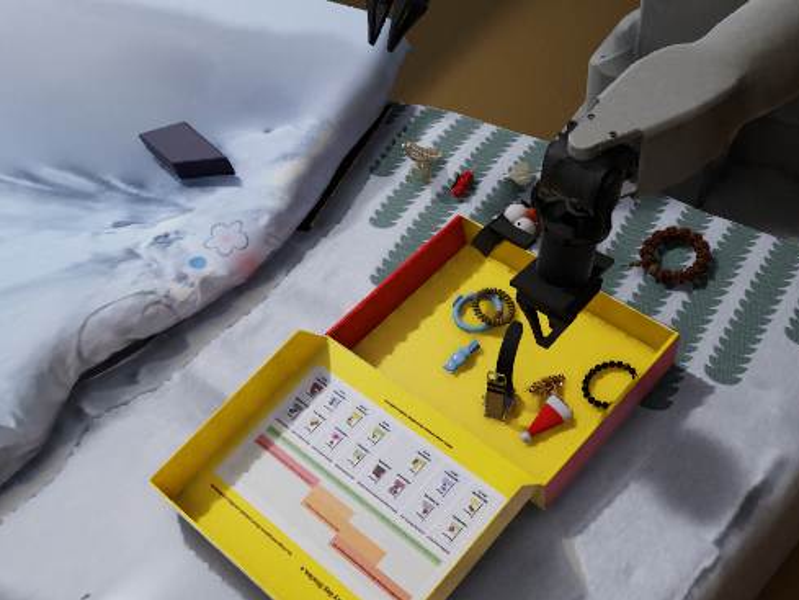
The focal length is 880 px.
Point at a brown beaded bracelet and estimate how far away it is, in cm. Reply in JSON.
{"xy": [698, 246], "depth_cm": 117.1}
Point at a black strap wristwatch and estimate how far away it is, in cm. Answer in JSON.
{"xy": [505, 396], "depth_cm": 106.0}
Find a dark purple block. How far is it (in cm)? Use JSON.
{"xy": [203, 156], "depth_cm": 123.3}
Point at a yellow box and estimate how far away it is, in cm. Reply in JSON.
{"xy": [347, 424], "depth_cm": 101.7}
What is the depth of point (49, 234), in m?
1.206
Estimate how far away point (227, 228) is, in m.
1.217
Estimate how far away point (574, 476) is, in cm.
100.1
